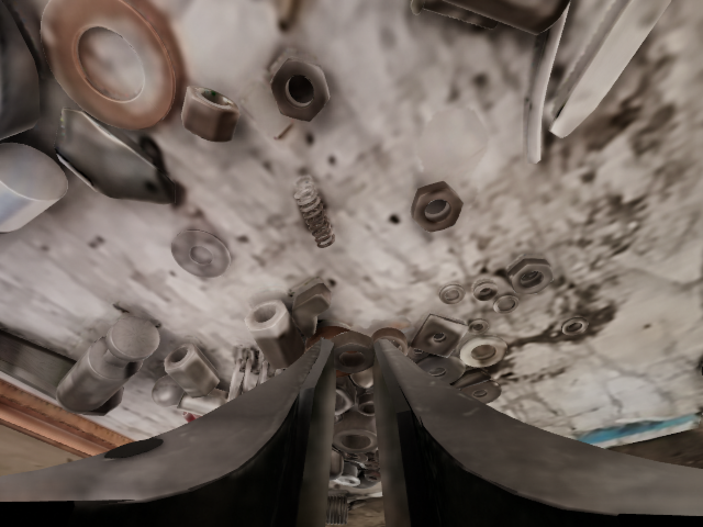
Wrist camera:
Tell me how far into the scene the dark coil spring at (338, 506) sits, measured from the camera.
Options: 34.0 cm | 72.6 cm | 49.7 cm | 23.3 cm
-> 23.3 cm
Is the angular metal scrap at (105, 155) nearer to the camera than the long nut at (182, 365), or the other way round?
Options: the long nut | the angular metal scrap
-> the angular metal scrap
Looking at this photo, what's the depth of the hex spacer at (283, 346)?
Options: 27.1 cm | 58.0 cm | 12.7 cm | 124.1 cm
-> 12.7 cm
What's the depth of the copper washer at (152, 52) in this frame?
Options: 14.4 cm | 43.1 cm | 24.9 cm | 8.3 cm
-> 8.3 cm
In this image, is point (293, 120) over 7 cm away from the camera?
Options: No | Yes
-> Yes
